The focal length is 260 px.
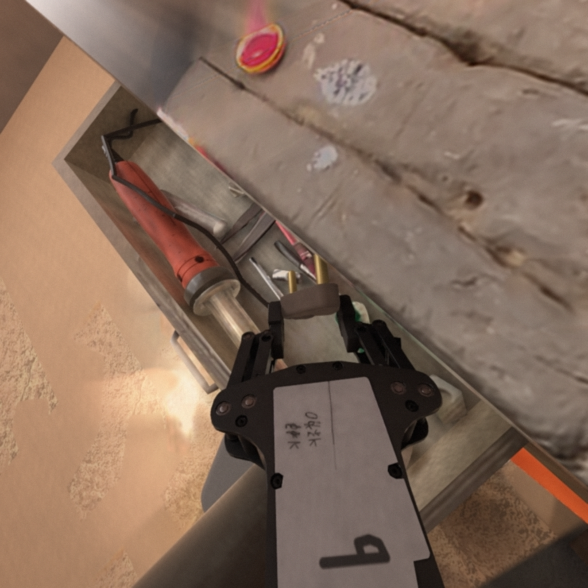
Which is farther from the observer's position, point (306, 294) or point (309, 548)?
point (306, 294)

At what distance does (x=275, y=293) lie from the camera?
21.9 centimetres

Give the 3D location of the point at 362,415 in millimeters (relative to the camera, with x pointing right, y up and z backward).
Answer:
(25, -45, -96)

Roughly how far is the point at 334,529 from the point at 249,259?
194 millimetres

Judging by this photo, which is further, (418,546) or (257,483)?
(257,483)

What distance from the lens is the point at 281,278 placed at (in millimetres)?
218

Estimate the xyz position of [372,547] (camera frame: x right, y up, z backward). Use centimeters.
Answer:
(2.0, -6.6, -6.8)

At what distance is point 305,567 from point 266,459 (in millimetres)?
28

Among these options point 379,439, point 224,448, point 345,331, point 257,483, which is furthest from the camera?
point 224,448

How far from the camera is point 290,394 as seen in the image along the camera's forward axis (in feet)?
0.344

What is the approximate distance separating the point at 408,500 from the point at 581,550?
0.965 meters

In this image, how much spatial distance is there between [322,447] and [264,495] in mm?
319

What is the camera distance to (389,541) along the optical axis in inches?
2.69

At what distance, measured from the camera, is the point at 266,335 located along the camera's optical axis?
13.9 centimetres

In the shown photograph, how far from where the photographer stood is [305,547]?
6.9 cm

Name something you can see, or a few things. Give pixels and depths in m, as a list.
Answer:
- plug (328, 293): 0.135 m

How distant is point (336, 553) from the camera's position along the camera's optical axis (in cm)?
6.7

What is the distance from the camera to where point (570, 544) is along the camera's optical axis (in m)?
0.617
